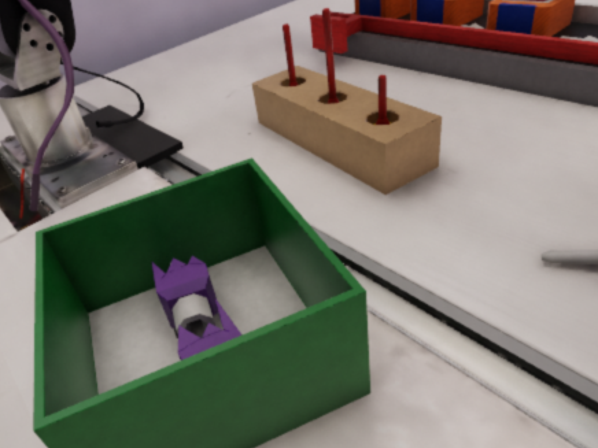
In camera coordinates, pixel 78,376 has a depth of 220 mm.
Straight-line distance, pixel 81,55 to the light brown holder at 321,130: 520 mm.
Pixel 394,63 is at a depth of 576 mm.
